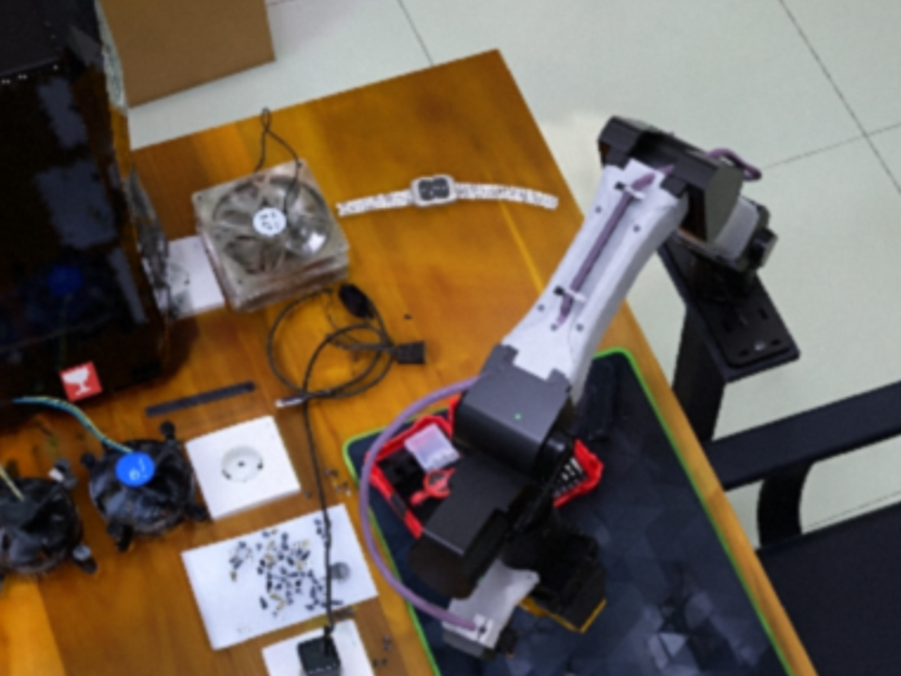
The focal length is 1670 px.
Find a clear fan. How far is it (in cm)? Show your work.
Pixel: (225, 211)
Endpoints: (208, 257), (333, 213)
Span in the image = sqrt((333 - 208)^2 + (257 - 213)^2) = 133 px
Actual span ≈ 12.8 cm
Depth = focal length * actual span / span in the image = 1670 * 12.8 / 133 = 160.7 cm
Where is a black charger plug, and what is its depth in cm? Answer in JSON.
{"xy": [320, 665], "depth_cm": 141.9}
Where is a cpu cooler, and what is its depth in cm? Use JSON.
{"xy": [31, 521], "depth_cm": 146.0}
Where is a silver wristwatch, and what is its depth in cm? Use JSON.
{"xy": [419, 195], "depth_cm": 169.6}
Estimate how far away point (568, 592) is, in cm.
131.0
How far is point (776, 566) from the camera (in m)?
1.837
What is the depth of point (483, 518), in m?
1.211
